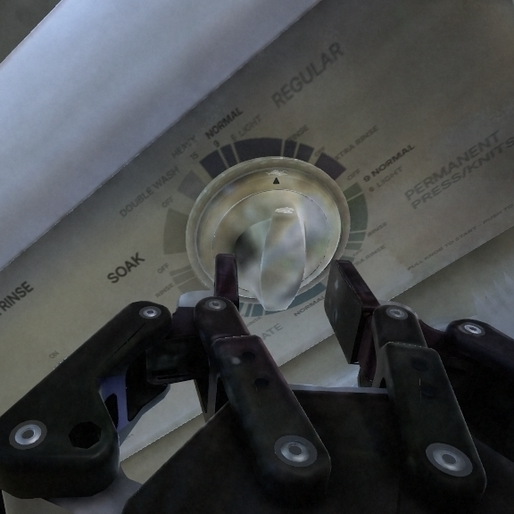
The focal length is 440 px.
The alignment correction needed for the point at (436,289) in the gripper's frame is 9.9 cm right and 3.8 cm down.
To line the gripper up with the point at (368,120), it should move 3.6 cm right and 5.6 cm up.
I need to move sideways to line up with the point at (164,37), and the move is 4.5 cm left.
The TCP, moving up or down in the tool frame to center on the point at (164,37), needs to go 8.5 cm up.
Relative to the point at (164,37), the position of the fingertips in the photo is lower.
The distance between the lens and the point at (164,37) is 16.7 cm.
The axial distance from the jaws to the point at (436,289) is 6.5 cm.
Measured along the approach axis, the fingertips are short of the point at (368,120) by 2.9 cm.
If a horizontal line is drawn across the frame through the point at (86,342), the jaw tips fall above it.
